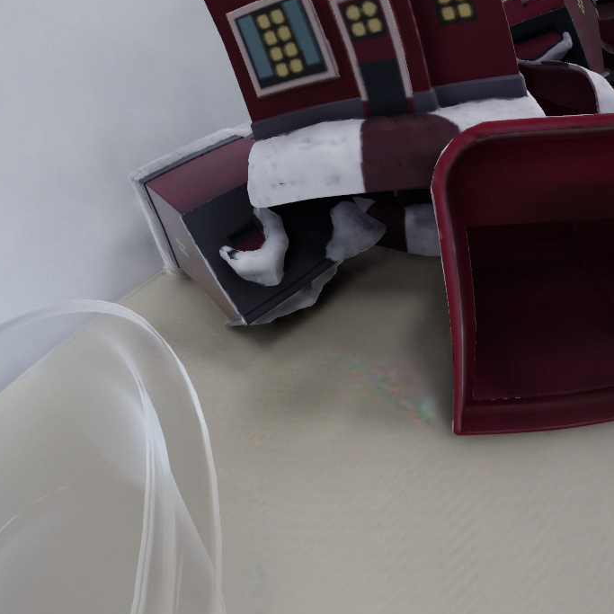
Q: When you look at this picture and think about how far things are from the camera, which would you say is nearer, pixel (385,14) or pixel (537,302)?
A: Pixel (385,14)
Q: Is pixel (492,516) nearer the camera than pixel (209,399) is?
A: Yes
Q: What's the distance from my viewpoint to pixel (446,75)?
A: ~3.3 inches
